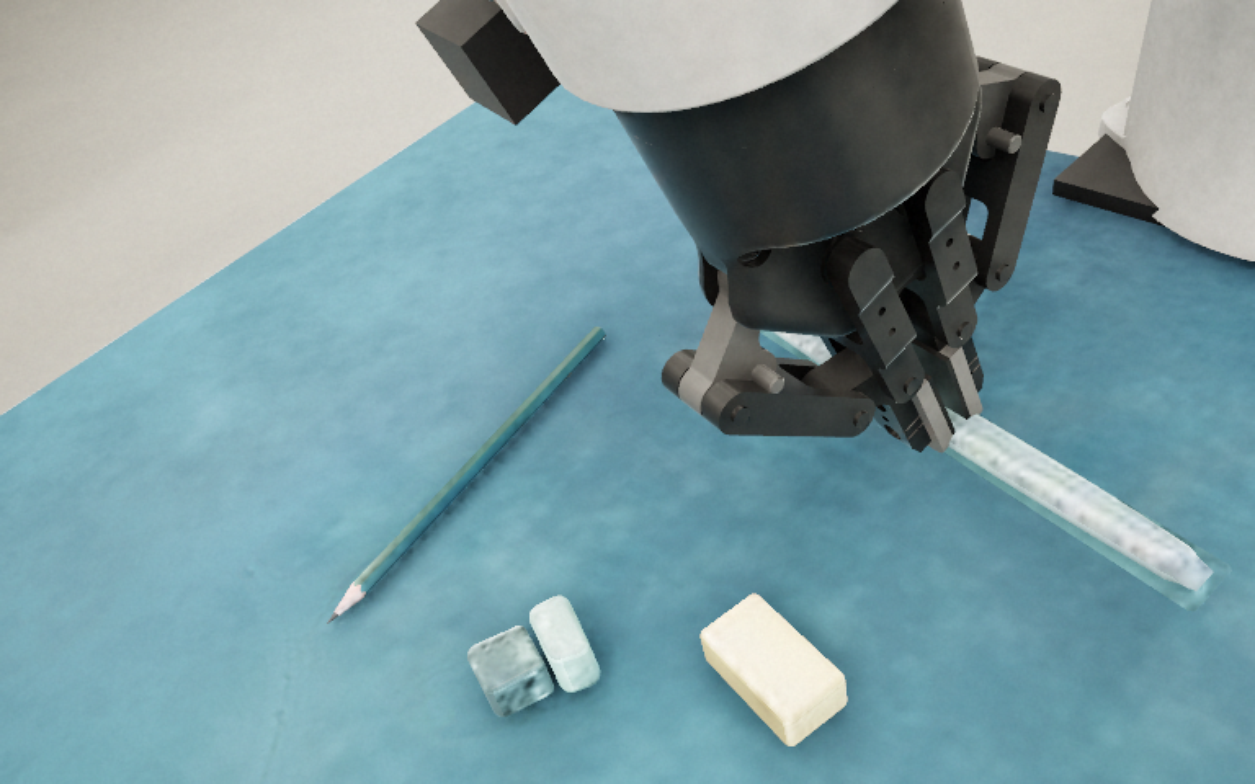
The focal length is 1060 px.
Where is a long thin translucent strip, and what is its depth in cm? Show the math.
Pixel: (1129, 549)
Endpoints: (952, 434), (1214, 591)
Size in pixels = √((1214 − 952)² + (591 − 434)²) = 305 px
Physical size ≈ 8.1 cm
Depth = focal length × physical size / size in pixels = 1060 × 8.1 / 305 = 28.2 cm
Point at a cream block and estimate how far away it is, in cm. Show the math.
Pixel: (790, 685)
Endpoints: (724, 614), (825, 721)
Size in pixels = √((825 − 724)² + (721 − 614)²) = 147 px
Physical size ≈ 4.4 cm
Depth = focal length × physical size / size in pixels = 1060 × 4.4 / 147 = 31.7 cm
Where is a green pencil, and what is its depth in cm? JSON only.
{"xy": [363, 579], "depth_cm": 39.0}
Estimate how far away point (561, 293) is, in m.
0.512
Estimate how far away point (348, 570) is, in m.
0.404
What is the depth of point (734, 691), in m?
0.333
